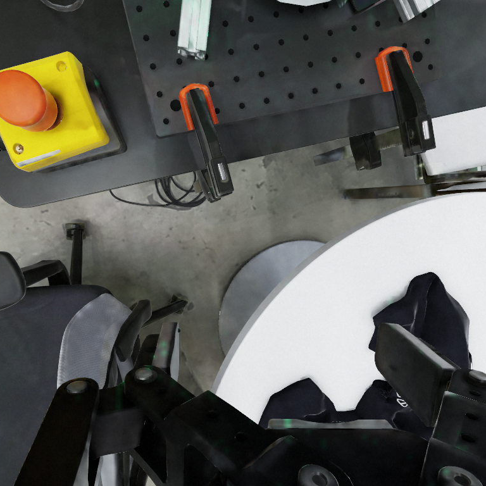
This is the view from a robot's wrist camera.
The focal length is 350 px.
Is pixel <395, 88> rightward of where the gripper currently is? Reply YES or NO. YES
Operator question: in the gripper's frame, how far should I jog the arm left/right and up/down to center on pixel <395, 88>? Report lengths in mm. 159 mm right; 151 mm up
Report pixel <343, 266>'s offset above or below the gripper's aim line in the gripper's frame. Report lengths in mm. 65 mm down
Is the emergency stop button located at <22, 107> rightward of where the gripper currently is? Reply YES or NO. NO
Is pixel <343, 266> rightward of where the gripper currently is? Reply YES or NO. YES
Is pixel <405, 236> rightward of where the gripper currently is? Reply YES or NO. YES
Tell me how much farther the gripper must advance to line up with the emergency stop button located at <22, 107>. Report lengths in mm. 103 mm
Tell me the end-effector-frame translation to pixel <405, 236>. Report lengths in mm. 265 mm right; 25 mm down; 351 mm forward
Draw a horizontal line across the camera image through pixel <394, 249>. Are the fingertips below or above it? below
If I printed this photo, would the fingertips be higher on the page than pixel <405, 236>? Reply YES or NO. NO
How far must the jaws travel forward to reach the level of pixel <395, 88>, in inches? 8.7 in
